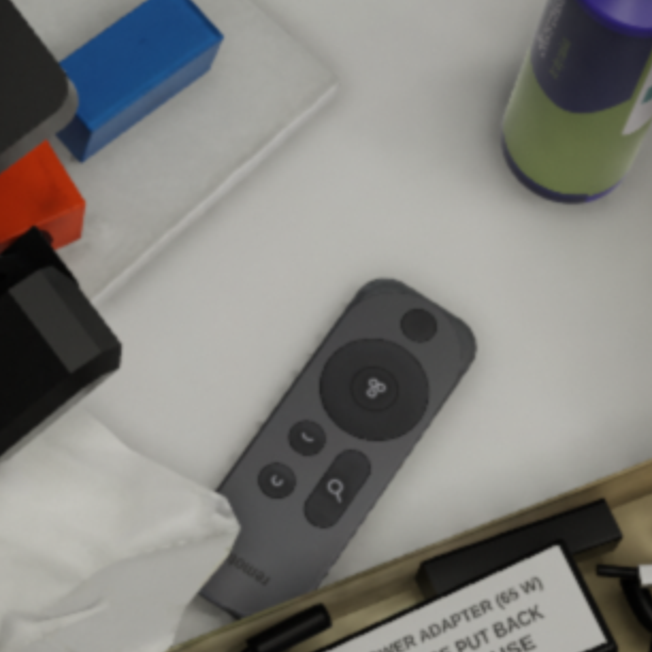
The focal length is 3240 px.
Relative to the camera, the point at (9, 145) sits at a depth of 0.998m.
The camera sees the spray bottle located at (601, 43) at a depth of 1.088m.
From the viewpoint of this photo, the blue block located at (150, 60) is 1.151m away.
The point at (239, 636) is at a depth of 1.086m.
